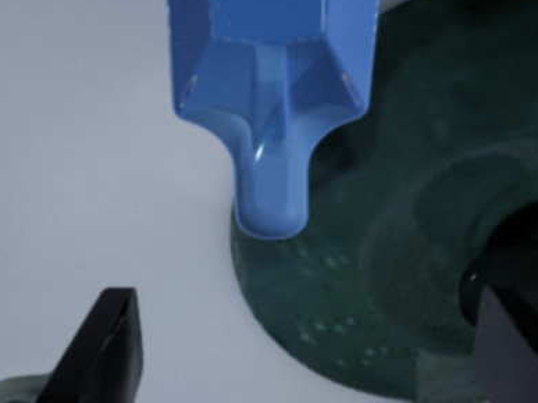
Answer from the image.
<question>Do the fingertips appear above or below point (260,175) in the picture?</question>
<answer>The fingertips appear below point (260,175) in the picture.</answer>
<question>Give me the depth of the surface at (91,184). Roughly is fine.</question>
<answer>Around 9 inches.</answer>
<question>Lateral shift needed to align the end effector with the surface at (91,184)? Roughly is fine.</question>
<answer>Looks like 3 inches to the left.</answer>
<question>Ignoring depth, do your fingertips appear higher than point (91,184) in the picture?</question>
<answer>No.</answer>
